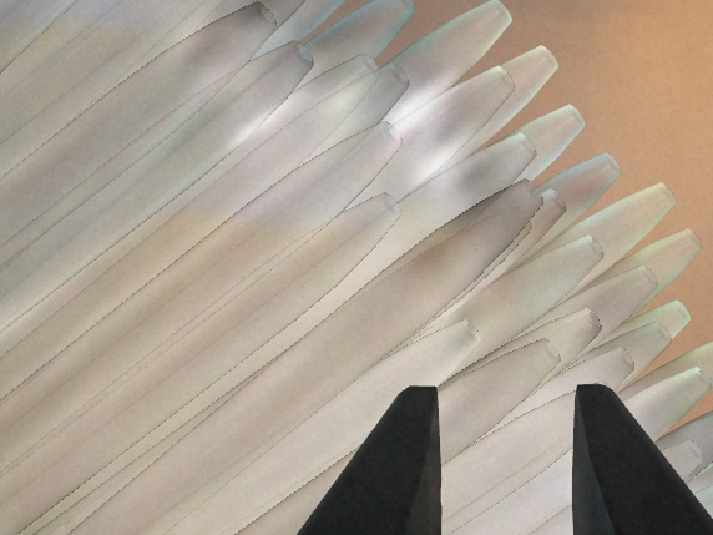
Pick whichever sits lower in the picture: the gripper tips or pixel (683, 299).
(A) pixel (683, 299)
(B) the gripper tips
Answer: B
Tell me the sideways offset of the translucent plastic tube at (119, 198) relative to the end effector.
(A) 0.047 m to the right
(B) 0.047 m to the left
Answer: B
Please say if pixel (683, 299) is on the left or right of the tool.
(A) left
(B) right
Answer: B
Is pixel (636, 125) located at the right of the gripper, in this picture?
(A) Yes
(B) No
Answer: A
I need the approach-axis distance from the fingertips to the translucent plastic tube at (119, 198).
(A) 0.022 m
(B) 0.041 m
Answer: B
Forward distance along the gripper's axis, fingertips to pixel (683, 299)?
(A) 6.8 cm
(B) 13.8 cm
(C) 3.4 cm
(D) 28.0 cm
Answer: A
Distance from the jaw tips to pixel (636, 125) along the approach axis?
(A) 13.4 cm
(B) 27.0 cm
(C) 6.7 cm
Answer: C
